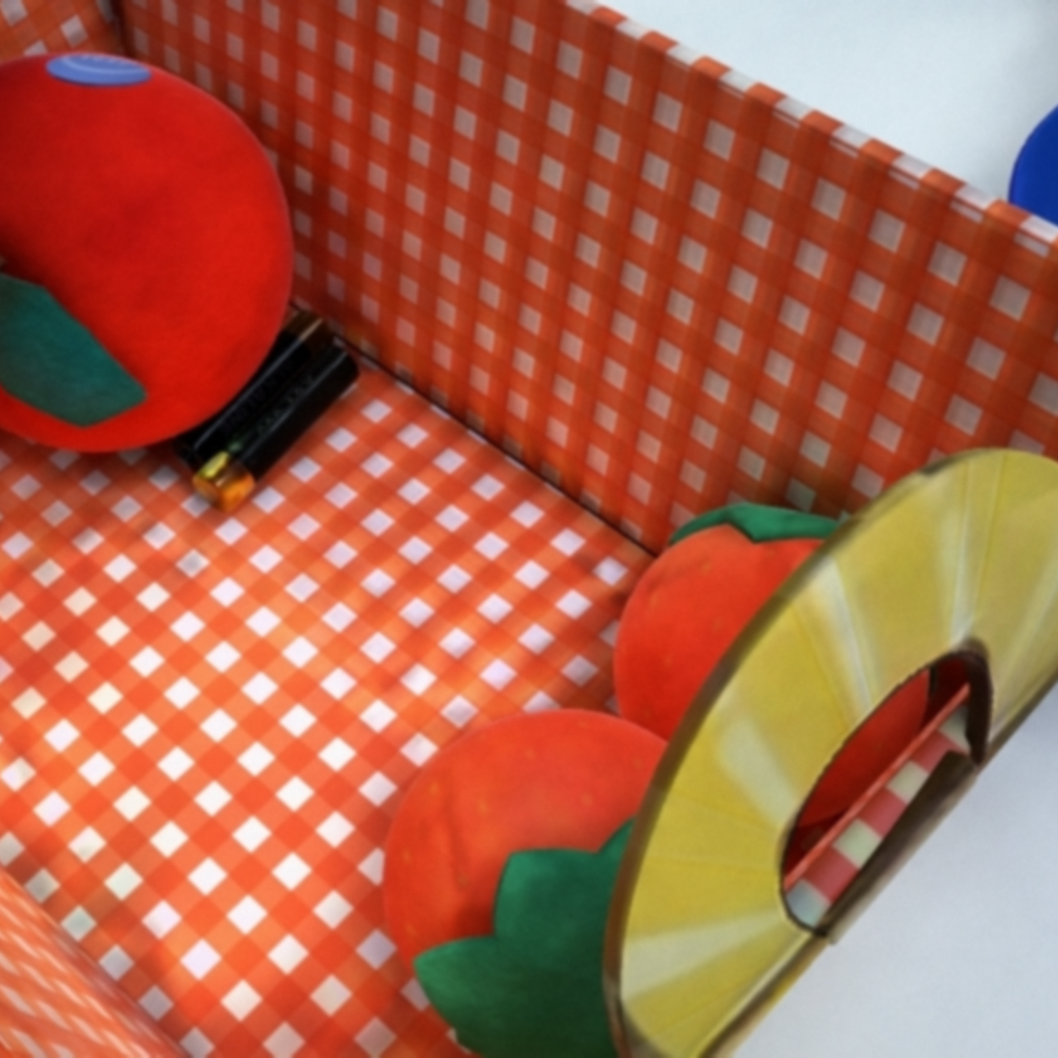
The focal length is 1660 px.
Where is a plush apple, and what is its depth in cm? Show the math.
Pixel: (138, 294)
Endpoints: (90, 53), (90, 451)
Apparent size = 451 − 53 = 398 px
Actual size ≈ 7.6 cm
Depth = focal length × actual size / apparent size = 1660 × 7.6 / 398 = 31.7 cm
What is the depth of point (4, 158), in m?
0.30
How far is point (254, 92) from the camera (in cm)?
34.6
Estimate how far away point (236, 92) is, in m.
0.35
